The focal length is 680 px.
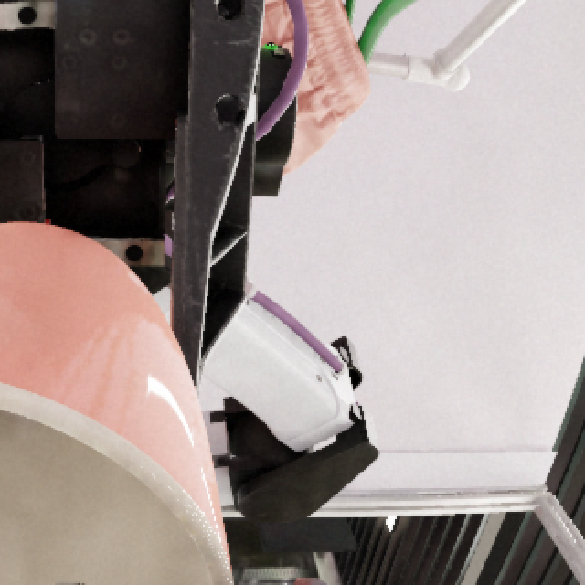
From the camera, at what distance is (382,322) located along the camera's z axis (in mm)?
891

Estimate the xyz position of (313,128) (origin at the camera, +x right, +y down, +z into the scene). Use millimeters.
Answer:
(18, -119, 490)

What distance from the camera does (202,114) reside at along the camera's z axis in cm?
17.7

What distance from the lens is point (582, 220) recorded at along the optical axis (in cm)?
89.3

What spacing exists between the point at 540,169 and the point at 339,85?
47.8cm

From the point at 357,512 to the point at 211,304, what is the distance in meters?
0.831

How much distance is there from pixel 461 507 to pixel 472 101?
0.594 m

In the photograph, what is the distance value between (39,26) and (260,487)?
0.354 meters

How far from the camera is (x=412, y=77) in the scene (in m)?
0.615

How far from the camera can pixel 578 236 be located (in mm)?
901

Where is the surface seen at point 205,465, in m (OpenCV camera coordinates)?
(-0.012, 0.025, 0.096)

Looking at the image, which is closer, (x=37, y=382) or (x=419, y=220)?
(x=37, y=382)

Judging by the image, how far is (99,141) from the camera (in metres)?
0.213

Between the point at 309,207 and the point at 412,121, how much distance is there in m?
0.162

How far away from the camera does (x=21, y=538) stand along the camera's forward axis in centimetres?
14.4

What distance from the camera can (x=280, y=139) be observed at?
0.288m

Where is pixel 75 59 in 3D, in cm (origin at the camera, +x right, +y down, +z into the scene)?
(-6.1, -7.1, 18.9)

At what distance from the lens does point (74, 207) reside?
22.4cm

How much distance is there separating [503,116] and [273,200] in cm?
31.1
